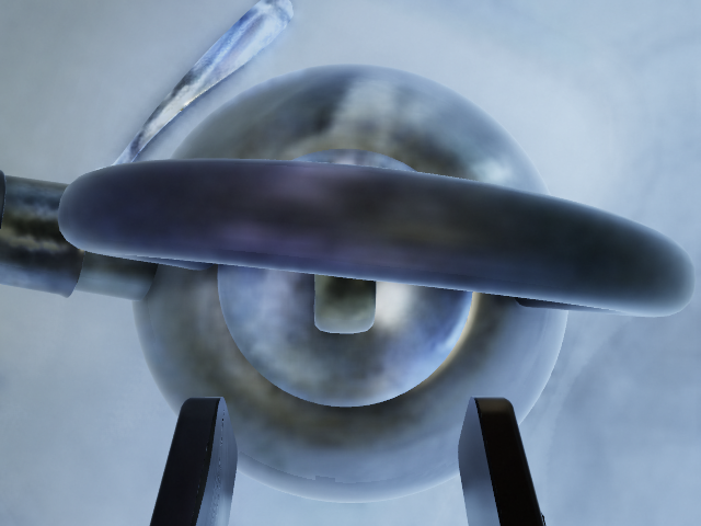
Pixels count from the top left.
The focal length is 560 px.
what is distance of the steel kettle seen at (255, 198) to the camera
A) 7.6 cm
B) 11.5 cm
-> A) 7.6 cm
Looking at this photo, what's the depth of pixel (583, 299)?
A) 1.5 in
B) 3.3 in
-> B) 3.3 in
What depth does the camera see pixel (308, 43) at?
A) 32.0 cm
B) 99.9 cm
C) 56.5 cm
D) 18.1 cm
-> A) 32.0 cm
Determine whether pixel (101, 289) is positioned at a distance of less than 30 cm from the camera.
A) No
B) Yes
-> B) Yes
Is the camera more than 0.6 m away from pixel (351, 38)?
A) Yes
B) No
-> B) No
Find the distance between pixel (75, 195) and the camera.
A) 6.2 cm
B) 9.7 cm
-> B) 9.7 cm
